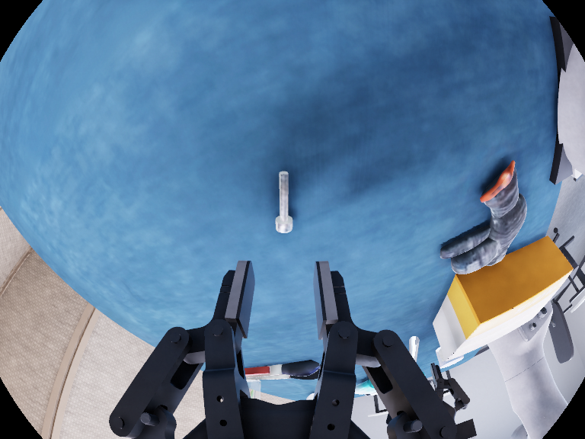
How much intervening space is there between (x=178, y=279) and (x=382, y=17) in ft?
0.891

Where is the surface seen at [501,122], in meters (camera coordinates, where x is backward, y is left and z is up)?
(-0.109, -0.157, 0.073)

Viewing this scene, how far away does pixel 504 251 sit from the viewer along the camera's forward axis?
16.1 cm

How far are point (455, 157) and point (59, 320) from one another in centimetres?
108.7

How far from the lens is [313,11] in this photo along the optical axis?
8.3 centimetres

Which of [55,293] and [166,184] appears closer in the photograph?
[166,184]

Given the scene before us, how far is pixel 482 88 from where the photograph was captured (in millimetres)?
98

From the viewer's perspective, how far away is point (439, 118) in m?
0.116

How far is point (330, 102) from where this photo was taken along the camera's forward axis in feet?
0.378

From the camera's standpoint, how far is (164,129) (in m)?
0.121

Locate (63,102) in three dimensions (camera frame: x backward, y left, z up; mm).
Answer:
(-96, 177, 90)

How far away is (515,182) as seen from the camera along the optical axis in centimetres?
12.1

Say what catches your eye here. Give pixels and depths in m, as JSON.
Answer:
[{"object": "dark grey glove", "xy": [504, 187], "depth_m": 0.121}]

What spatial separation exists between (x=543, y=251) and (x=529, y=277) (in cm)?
6.2

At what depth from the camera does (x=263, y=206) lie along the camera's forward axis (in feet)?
0.519

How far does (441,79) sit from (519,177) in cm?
13.4

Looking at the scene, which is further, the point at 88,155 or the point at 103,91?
the point at 88,155

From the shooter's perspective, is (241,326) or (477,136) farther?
(477,136)
